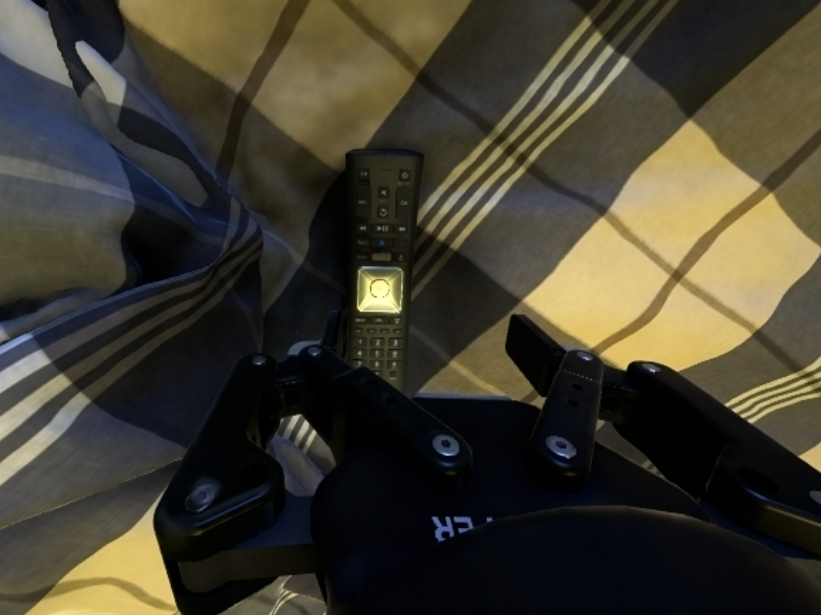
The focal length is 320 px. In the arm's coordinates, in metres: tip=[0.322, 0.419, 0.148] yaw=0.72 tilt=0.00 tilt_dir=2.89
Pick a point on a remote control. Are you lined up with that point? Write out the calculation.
Remote control: pixel (373, 316)
Spot straight below the gripper: (408, 283)
Error right in the picture ≈ -0.024 m
Error up in the picture ≈ -0.024 m
Picture right, in the arm's axes = (cos(yaw), sin(yaw)) = (cos(0.72), sin(0.72)) = (0.752, 0.659)
Picture up, in the arm's axes = (-sin(yaw), cos(yaw)) = (-0.659, 0.752)
Move = error right × picture right + error up × picture up = -0.024 × (0.752, 0.659) + (-0.024) × (-0.659, 0.752) = (-0.002, -0.034) m
Goal = tip + move = (0.322, 0.419) + (-0.002, -0.034) = (0.320, 0.385) m
Distance to move = √((-0.002)² + (-0.034)²) = 0.034 m
Lined up (within 0.02 m)? 0.034 ≥ 0.02, so no
